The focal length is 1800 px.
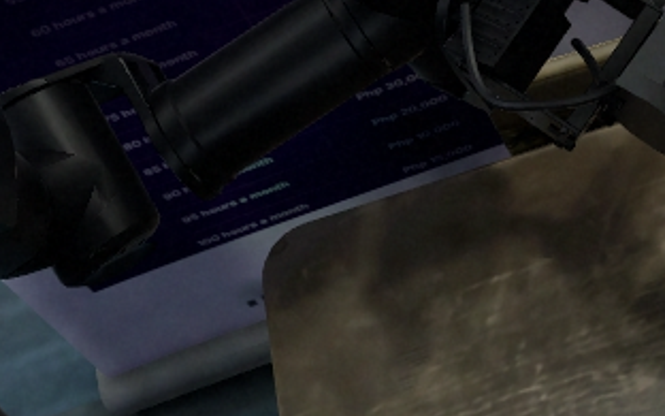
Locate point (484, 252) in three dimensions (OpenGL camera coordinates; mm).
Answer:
(106, -31, -1256)

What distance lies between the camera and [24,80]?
1687mm

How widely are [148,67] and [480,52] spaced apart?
0.837 feet

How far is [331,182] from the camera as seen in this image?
74.86 inches

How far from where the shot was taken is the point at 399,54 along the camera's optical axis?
115.2 centimetres

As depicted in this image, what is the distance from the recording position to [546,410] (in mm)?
1184

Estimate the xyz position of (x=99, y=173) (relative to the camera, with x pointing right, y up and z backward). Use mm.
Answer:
(-146, 22, -1145)

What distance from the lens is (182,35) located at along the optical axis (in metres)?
1.672

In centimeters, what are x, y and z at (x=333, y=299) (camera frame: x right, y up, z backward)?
(0.1, -6.4, -128.0)

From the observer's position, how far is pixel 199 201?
6.202 feet

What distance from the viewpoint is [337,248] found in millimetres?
1299

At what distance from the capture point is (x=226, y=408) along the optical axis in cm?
214.0

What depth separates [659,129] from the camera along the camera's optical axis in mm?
1075
